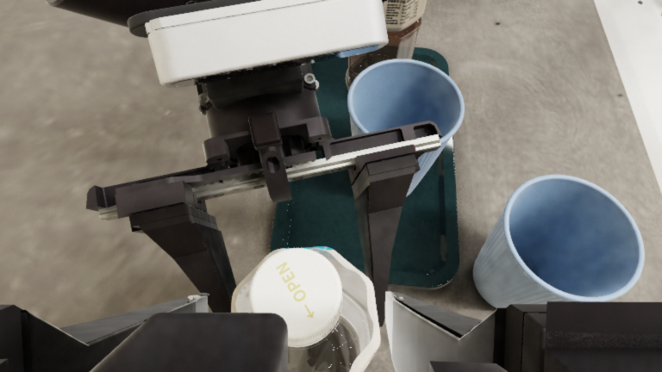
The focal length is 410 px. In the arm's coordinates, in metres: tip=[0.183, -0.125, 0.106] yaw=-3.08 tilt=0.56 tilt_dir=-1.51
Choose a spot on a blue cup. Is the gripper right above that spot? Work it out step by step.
Blue cup: pixel (548, 260)
Spot straight below the gripper: (318, 360)
Offset right in the picture ~ 0.185 m
Offset up in the picture ~ 0.073 m
Picture right, in the arm's axes = (cos(yaw), sin(yaw)) = (cos(-3.08), sin(-3.08)) = (-0.998, -0.062)
Picture up, in the arm's axes = (-sin(yaw), cos(yaw)) = (0.062, -0.998)
Move = offset right * picture right + offset up * picture up = 0.185 * (-0.998, -0.062) + 0.073 * (0.062, -0.998) = (-0.180, -0.084) m
Goal = tip + move = (0.183, -0.125) + (-0.180, -0.084) = (0.003, -0.209) m
Distance to move = sqrt((-0.180)**2 + (-0.084)**2) = 0.199 m
Lined up (within 0.02 m)? 0.199 >= 0.02, so no
